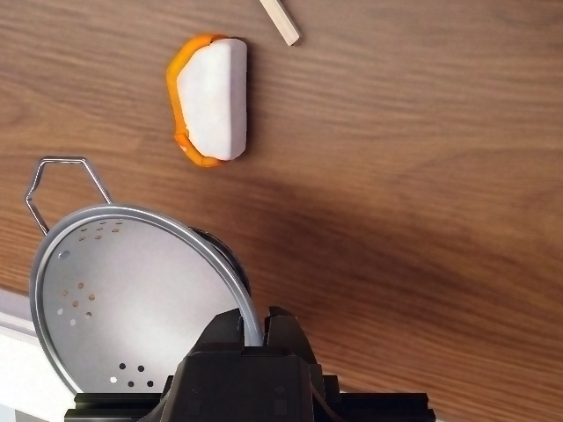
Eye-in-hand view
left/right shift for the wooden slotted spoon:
right 9mm
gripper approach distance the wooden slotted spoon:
77mm
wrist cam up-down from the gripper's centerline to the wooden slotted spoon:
up 110mm
